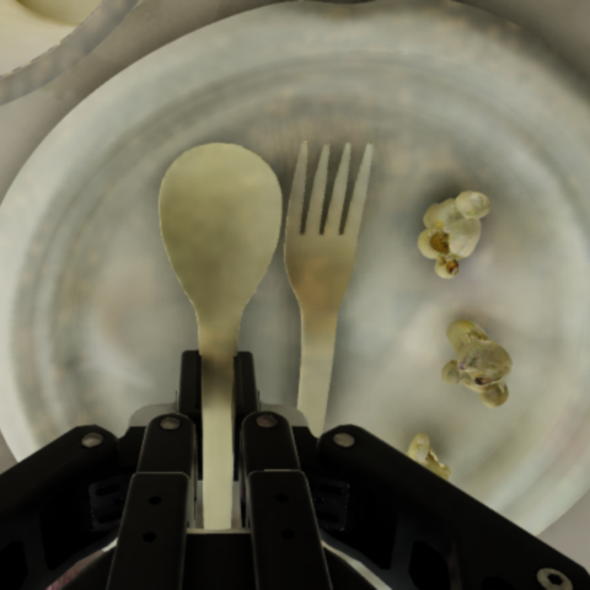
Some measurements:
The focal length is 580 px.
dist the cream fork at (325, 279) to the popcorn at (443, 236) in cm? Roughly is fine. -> 4
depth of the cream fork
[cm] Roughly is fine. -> 19
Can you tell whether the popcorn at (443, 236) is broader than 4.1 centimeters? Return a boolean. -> False
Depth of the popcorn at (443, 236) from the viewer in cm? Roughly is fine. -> 18
